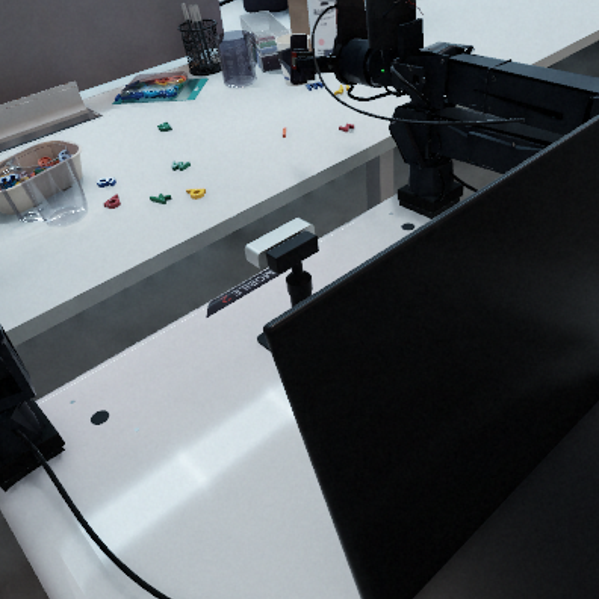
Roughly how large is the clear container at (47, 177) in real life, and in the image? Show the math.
Physical size ≈ 10.6 cm
Edges: (7, 201), (77, 175)
Apparent size = √((77 - 7)² + (201 - 175)²) = 75 px
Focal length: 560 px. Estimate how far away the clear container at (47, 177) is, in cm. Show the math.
Distance from the camera = focal length × physical size / apparent size = 560 × 10.6 / 75 = 79.1 cm
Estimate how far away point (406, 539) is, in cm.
36.3
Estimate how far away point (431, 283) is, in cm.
30.4
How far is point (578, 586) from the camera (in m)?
0.390
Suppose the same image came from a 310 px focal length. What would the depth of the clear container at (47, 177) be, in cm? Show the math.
Distance from the camera = focal length × physical size / apparent size = 310 × 10.6 / 75 = 43.8 cm
